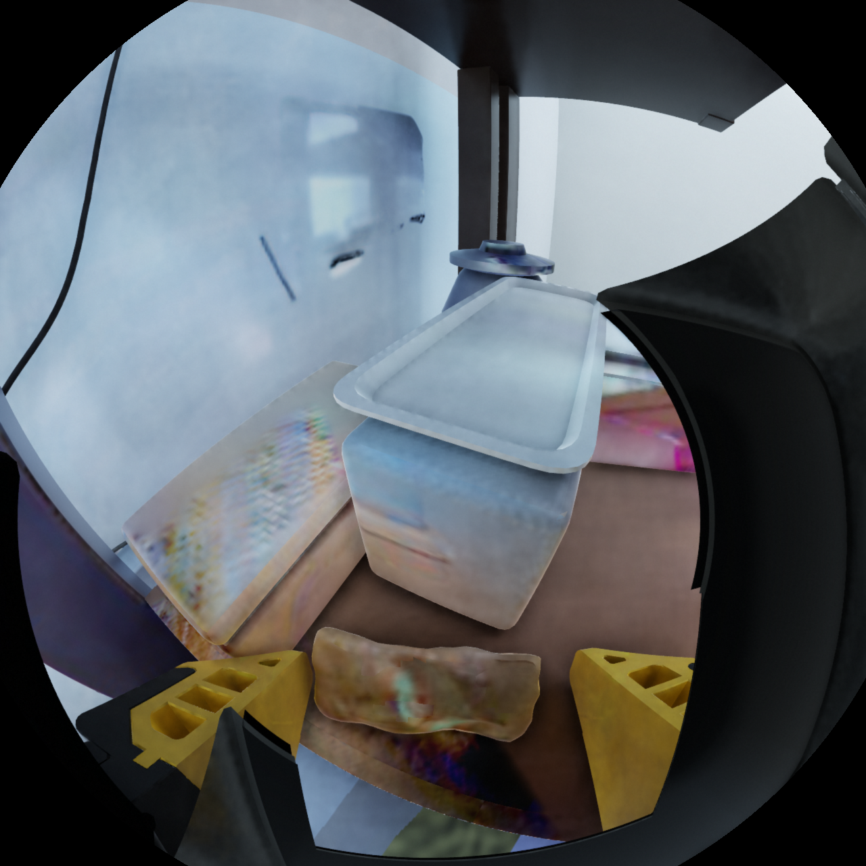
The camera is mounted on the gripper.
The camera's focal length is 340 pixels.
The rectangular tray-like lid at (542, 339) lies to the gripper's right.
Measured against the surface at (179, 503) and the surface at (257, 496), the gripper tips sit closer to the surface at (257, 496).
Along the tool axis, the surface at (519, 254) sits beyond the tool tip by 7 in.
The distance from the camera to the rectangular tray-like lid is 5 in.
To be aimed dead at the rectangular tray-like lid, I should move in my camera view up.
For alignment with the surface at (519, 254), the direction of travel is right.
